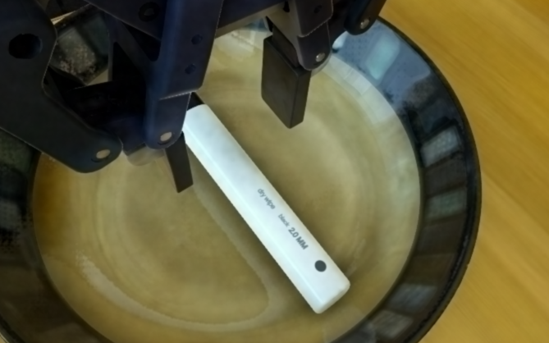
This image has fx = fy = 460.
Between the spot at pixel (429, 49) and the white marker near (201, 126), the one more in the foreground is the white marker near (201, 126).
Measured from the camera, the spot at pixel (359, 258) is 0.207 metres away.
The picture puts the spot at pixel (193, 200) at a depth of 0.224 metres.
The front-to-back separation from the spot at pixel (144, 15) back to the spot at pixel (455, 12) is 0.221 metres.
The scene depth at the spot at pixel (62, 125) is 0.110 metres.
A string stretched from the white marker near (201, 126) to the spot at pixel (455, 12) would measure 0.218 metres.
